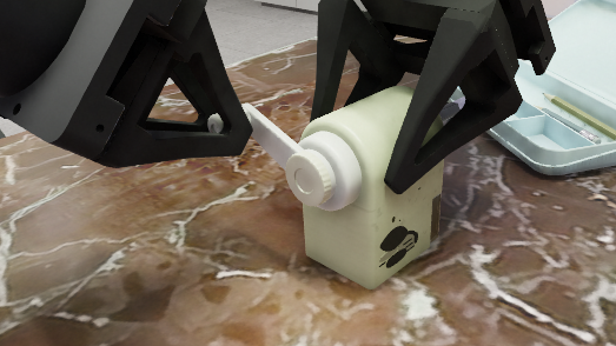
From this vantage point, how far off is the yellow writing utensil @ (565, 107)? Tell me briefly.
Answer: Somewhere near 45.2 cm.
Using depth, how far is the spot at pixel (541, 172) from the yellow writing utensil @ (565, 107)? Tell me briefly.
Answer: Somewhere around 11.0 cm.
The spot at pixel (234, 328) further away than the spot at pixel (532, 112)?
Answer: no
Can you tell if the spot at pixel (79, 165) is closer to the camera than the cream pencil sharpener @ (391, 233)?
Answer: no
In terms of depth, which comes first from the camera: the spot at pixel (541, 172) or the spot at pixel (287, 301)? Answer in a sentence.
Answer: I'd say the spot at pixel (287, 301).
